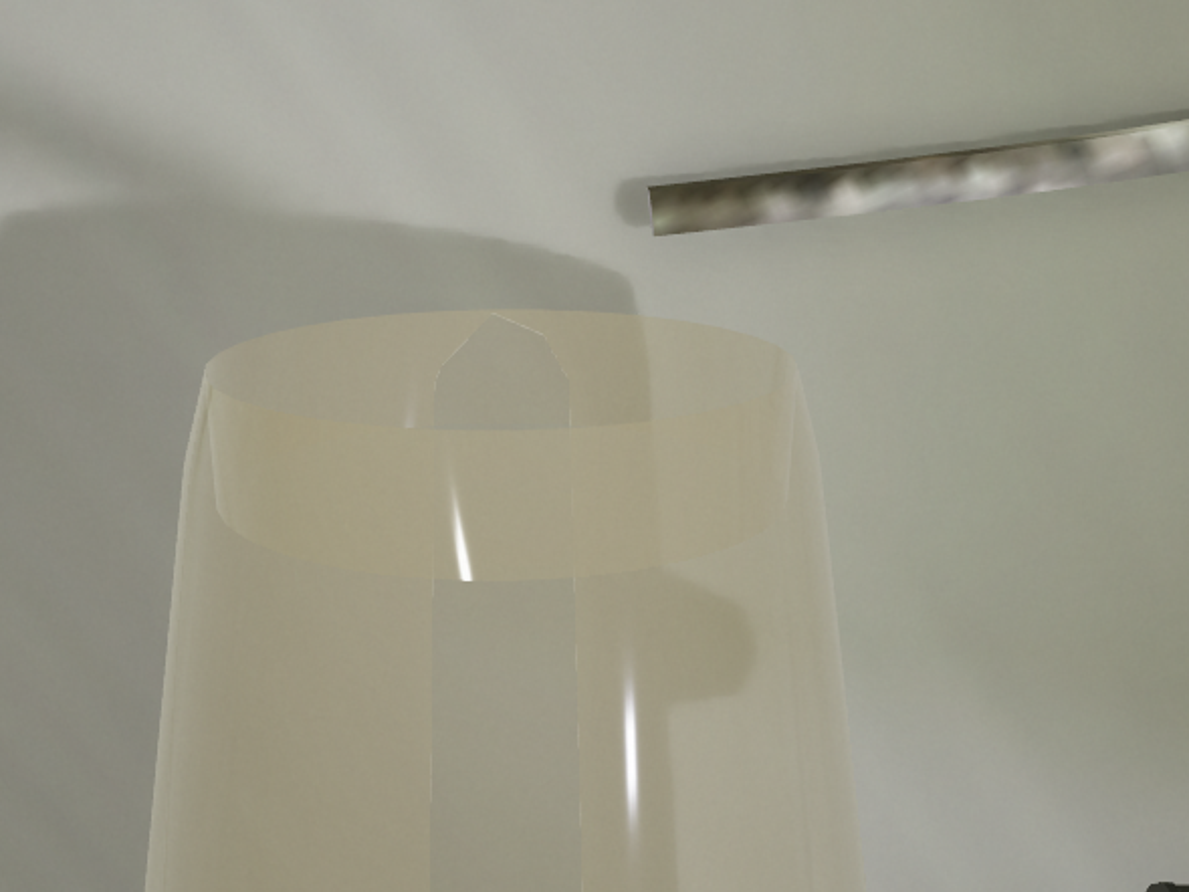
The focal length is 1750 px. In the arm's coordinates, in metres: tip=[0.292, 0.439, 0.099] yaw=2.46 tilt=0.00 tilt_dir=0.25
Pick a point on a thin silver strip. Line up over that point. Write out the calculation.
Thin silver strip: pixel (727, 210)
Going straight down, the gripper lands at: (512, 681)
Error right in the picture ≈ 0.016 m
Error up in the picture ≈ 0.041 m
Picture right, in the arm's axes = (cos(yaw), sin(yaw)) = (cos(2.46), sin(2.46)) = (-0.777, 0.630)
Picture up, in the arm's axes = (-sin(yaw), cos(yaw)) = (-0.630, -0.777)
Move = error right × picture right + error up × picture up = 0.016 × (-0.777, 0.630) + 0.041 × (-0.630, -0.777) = (-0.038, -0.022) m
Goal = tip + move = (0.292, 0.439) + (-0.038, -0.022) = (0.254, 0.417) m
Distance to move = √((-0.038)² + (-0.022)²) = 0.044 m
Lined up before the move (within 0.02 m)? 0.044 ≥ 0.02, so no
